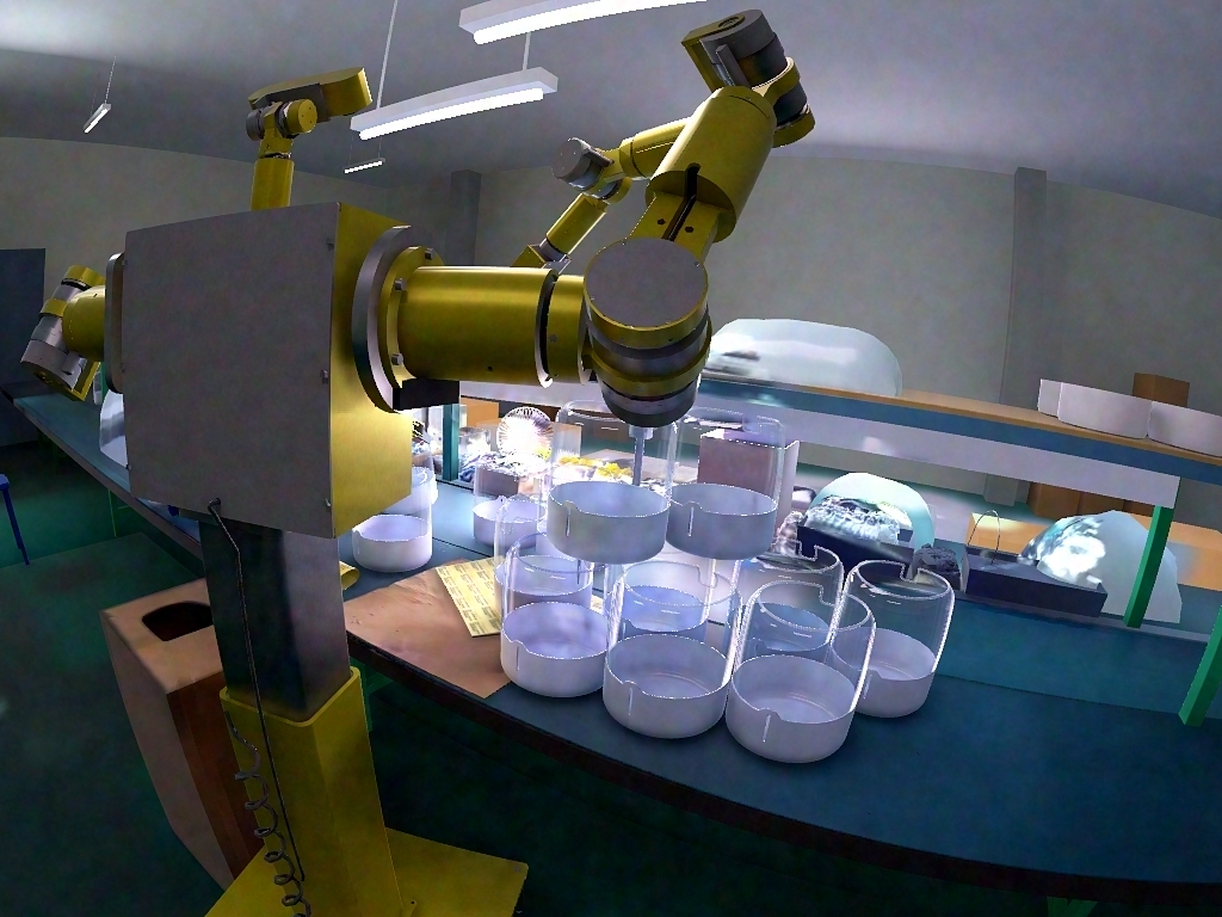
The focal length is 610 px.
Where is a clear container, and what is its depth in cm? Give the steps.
Position in the image: (648, 693)
Edge pixels: (606, 641), (733, 657)
Apparent size = √((733 − 606)² + (657 − 641)²) = 128 px
Actual size ≈ 16.7 cm
Distance = focal length × actual size ÷ apparent size = 610 × 16.7 ÷ 128 = 79.6 cm
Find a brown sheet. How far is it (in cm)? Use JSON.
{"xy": [423, 623], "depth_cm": 99.2}
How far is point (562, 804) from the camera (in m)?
1.496
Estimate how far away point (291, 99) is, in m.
0.522
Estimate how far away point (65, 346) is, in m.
0.571
